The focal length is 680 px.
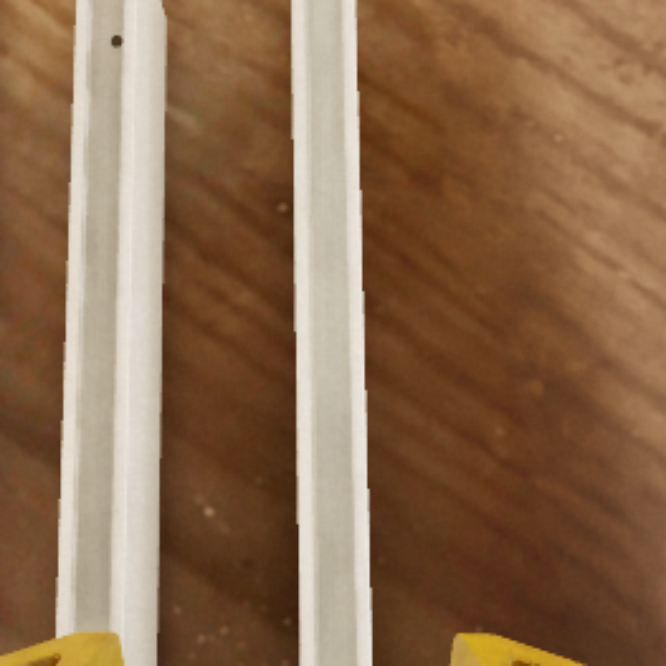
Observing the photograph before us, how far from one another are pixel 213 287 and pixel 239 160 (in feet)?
0.150

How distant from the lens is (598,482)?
0.219 meters

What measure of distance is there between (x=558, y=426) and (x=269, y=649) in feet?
0.382

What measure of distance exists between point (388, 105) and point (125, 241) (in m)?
0.109

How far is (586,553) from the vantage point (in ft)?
0.700

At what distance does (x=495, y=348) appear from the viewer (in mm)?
229

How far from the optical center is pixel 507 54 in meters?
0.256

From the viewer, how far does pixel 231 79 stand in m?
0.251

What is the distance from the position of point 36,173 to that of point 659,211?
0.212 meters

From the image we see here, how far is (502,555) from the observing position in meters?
0.212

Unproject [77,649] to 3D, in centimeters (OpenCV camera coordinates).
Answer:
(-3.1, 3.8, 7.6)

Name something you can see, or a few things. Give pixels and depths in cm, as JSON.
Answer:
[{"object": "white molding strip", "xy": [322, 140], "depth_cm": 21.4}]

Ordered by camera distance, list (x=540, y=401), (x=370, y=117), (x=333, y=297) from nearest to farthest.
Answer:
1. (x=333, y=297)
2. (x=540, y=401)
3. (x=370, y=117)

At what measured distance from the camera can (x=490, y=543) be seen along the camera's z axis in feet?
0.699

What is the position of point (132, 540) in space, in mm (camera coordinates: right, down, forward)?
(-56, 58, 178)

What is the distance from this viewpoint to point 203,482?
0.215m

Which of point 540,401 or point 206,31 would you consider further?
point 206,31

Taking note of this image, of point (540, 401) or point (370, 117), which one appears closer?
point (540, 401)
